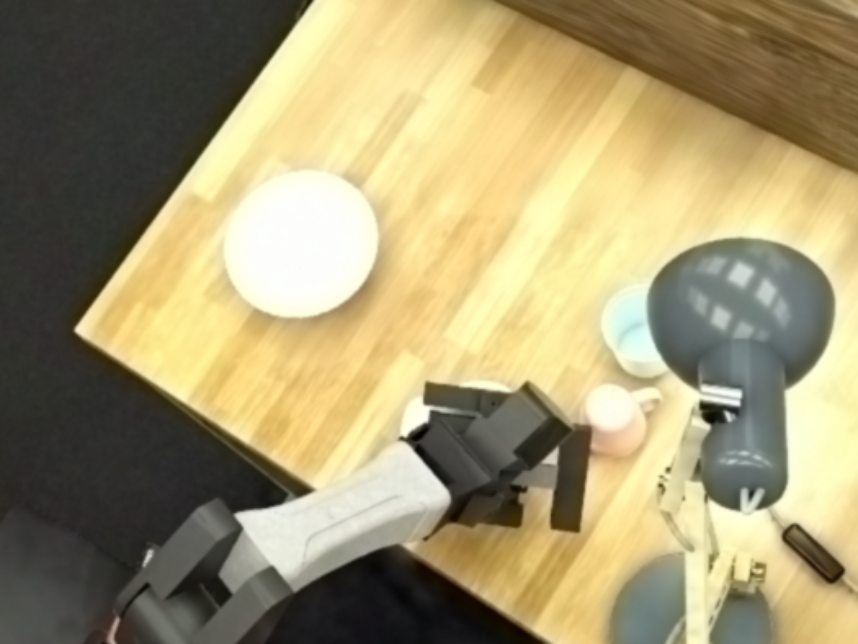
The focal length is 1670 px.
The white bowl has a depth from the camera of 171 cm.
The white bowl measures 16 cm across.
